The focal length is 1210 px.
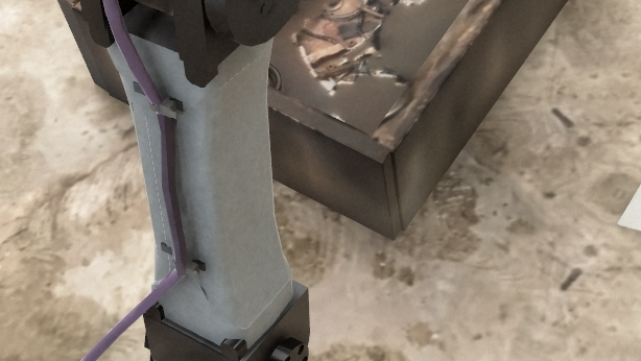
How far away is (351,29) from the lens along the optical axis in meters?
0.93

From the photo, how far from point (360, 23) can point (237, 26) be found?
480 millimetres

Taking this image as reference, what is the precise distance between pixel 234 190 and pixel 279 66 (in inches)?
14.66

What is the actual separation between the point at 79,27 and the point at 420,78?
0.26m

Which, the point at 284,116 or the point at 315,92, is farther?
the point at 315,92

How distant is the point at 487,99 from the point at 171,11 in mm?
431

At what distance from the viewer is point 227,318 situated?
608mm

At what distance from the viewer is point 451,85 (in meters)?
0.80

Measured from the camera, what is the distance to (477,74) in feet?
2.73

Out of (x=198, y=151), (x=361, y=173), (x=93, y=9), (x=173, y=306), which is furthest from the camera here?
(x=361, y=173)

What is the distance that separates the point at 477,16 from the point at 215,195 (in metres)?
0.32

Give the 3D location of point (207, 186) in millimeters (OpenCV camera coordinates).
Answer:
(-51, 3, 546)

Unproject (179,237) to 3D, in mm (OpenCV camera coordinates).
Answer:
(-66, 26, 562)

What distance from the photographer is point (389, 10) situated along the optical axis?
938mm

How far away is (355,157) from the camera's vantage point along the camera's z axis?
77.3cm

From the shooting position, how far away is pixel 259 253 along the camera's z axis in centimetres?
60.7

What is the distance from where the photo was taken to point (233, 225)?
57.4 centimetres

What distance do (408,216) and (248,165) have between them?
11.28 inches

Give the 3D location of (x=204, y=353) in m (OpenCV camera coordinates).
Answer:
(-0.061, 0.091, 0.632)

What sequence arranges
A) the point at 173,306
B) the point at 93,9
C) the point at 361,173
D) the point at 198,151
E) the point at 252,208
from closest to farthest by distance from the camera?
the point at 93,9 → the point at 198,151 → the point at 252,208 → the point at 173,306 → the point at 361,173

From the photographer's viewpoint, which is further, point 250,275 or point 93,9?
point 250,275

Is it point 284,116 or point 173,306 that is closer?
point 173,306

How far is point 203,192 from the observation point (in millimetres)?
549
